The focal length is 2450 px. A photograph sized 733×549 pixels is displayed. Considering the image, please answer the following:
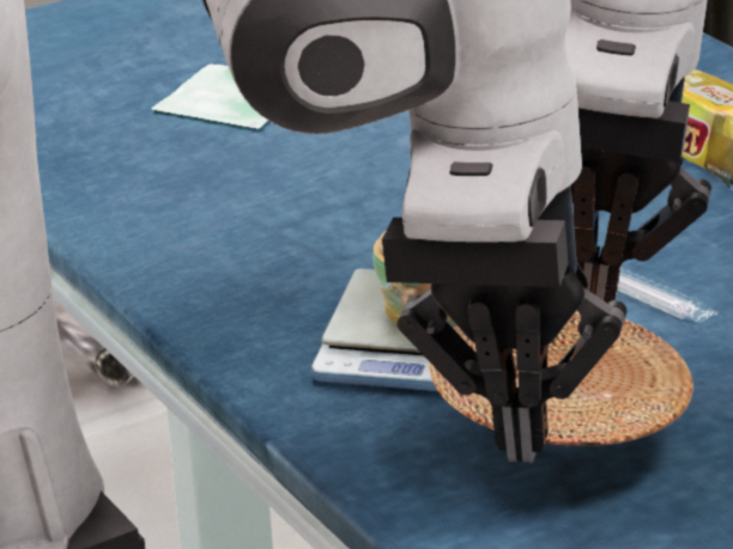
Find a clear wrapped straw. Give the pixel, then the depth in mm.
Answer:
(652, 297), 1613 mm

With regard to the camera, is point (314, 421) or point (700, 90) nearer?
point (314, 421)

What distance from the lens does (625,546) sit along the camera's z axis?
4.535ft

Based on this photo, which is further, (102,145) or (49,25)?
(49,25)

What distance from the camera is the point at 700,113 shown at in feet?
5.829

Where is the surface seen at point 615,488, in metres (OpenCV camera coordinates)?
(0.146, 0.126, 1.433)

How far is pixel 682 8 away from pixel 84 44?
78.5 cm

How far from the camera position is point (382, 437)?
149.4cm

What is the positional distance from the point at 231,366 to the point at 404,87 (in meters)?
0.413

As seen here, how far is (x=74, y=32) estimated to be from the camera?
6.796 feet

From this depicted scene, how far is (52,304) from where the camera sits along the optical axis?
1.362m

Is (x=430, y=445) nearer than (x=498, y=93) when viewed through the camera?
No

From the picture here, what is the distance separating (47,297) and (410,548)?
250 mm

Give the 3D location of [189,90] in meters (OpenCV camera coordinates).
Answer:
(-0.140, -0.147, 1.946)

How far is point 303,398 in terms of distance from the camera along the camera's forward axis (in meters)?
1.537

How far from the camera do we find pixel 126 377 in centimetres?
295.5

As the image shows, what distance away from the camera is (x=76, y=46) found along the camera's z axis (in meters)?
2.046

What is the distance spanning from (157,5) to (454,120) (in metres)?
0.918
